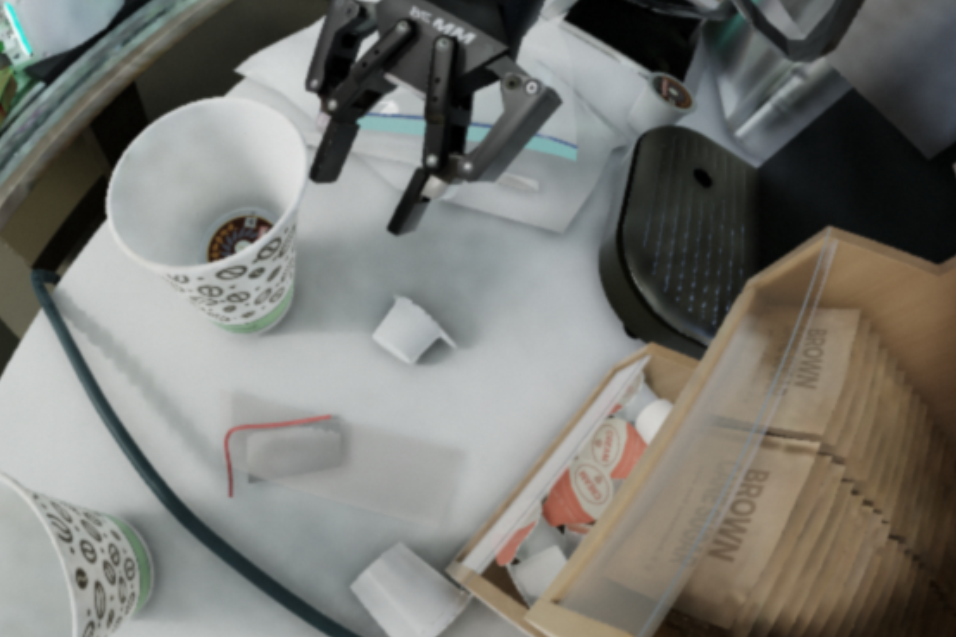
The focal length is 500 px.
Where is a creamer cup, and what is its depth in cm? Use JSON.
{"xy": [406, 318], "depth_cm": 26.2}
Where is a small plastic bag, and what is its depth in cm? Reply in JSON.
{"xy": [382, 466], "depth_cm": 25.6}
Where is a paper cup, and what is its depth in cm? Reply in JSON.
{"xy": [38, 551], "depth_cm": 14.8}
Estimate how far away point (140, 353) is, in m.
0.230
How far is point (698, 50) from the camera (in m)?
0.519
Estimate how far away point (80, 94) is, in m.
0.353
